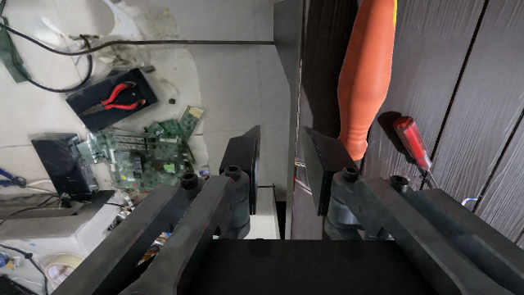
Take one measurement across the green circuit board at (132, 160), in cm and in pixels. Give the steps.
Actual size ≈ 20.8 cm
Opposite edges: (104, 156), (185, 168)
Apparent size = √((185 − 104)² + (168 − 156)²) = 82 px
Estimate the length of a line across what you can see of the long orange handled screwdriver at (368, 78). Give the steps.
Actual size ≈ 3.0 cm
Opposite edges: (340, 71), (388, 83)
Apparent size = √((388 − 340)² + (83 − 71)²) = 49 px
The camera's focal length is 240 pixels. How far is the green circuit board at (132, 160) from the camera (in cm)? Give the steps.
Depth = focal length × actual size / apparent size = 240 × 20.8 / 82 = 60.9 cm
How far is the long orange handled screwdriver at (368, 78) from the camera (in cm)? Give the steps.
Depth = focal length × actual size / apparent size = 240 × 3.0 / 49 = 14.7 cm
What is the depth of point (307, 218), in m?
0.23
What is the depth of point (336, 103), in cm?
17.9
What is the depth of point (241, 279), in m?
0.04
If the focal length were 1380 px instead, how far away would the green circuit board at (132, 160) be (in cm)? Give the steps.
Depth = focal length × actual size / apparent size = 1380 × 20.8 / 82 = 350.0 cm
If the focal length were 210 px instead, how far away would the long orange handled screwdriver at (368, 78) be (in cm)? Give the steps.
Depth = focal length × actual size / apparent size = 210 × 3.0 / 49 = 12.9 cm
